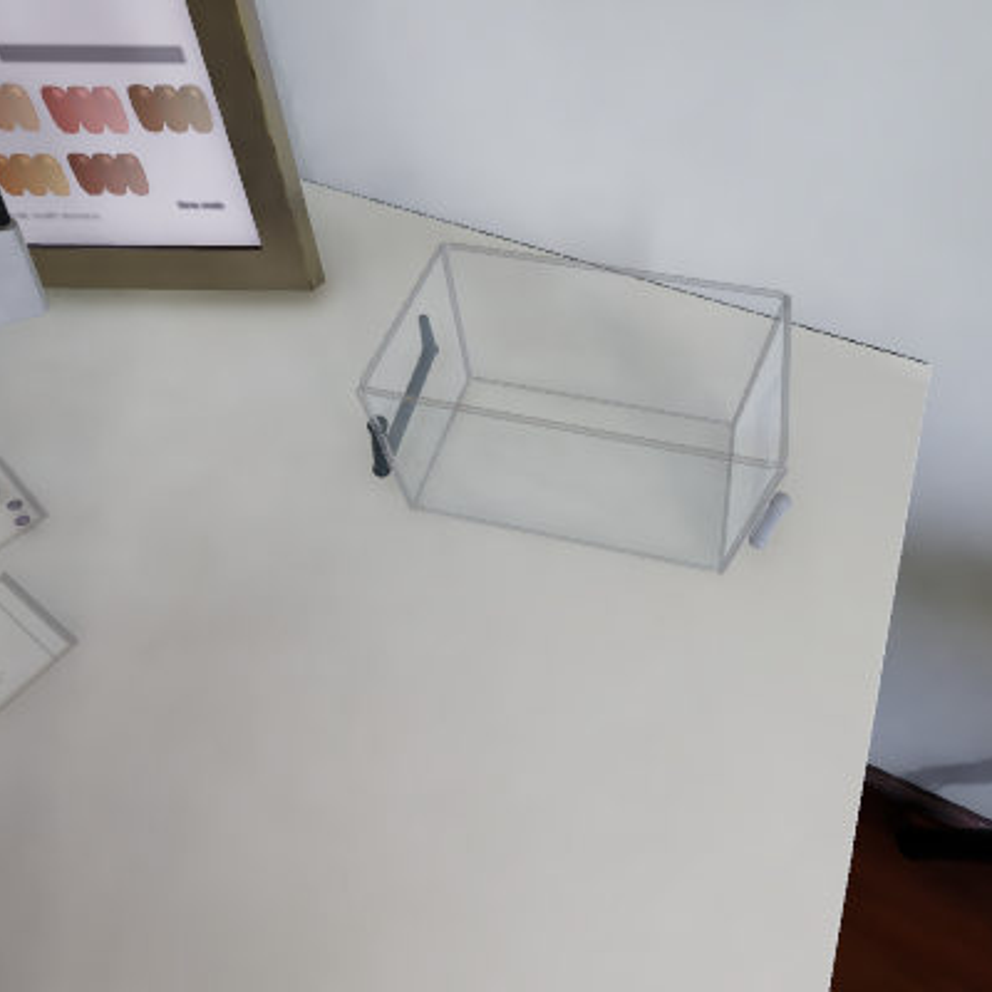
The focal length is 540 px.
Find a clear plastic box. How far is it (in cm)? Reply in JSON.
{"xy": [601, 435], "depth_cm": 16.1}
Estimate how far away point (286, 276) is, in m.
0.292
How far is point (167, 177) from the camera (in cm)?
27.1
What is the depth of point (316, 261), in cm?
30.0
